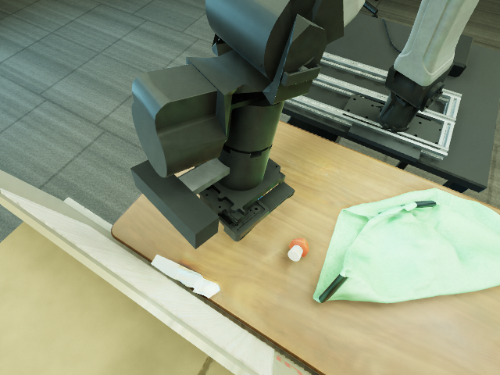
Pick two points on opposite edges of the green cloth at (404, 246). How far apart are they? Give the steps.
Real size ≈ 14.9 cm
Edge pixels: (398, 196), (412, 299)
Apparent size = √((412 − 398)² + (299 − 196)²) = 104 px
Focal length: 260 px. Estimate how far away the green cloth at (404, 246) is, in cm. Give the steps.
Distance = focal length × real size ÷ apparent size = 260 × 14.9 ÷ 104 = 37.2 cm
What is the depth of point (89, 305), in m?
0.247
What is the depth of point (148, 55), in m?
1.850
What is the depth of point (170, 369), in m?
0.222
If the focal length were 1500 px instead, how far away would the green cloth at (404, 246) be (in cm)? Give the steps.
Distance = focal length × real size ÷ apparent size = 1500 × 14.9 ÷ 104 = 214.9 cm
